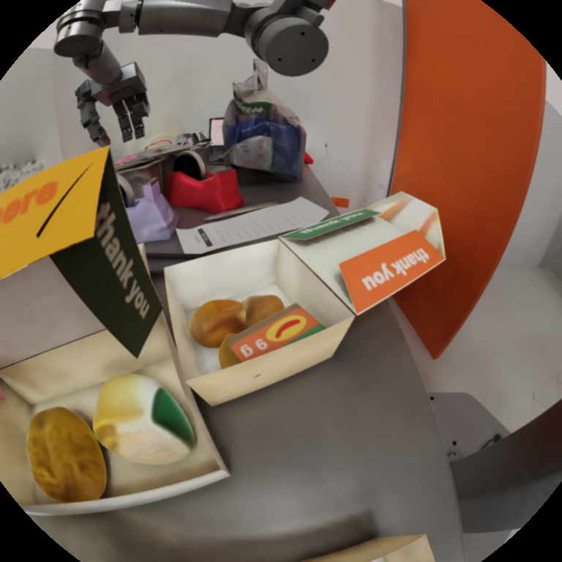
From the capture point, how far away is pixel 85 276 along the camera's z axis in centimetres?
6.7

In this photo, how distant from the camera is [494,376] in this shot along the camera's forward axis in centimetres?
86.9

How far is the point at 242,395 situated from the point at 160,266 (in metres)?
0.20

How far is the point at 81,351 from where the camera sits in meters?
0.12

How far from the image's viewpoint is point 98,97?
0.823 ft

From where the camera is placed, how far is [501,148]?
1.574ft

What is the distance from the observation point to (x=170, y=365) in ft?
0.54

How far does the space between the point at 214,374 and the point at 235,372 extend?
13mm

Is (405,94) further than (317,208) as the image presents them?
Yes

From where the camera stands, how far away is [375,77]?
2.794ft

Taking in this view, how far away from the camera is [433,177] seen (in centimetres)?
88.1

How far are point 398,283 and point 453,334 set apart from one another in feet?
3.40

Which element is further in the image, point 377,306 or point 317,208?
point 317,208

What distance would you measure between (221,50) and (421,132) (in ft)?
3.50

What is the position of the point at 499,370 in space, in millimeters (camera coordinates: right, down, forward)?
(1262, 518, 889)

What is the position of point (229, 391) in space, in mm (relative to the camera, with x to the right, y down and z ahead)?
(-33, 70, 137)

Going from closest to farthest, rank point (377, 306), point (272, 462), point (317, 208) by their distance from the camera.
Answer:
point (272, 462) → point (377, 306) → point (317, 208)
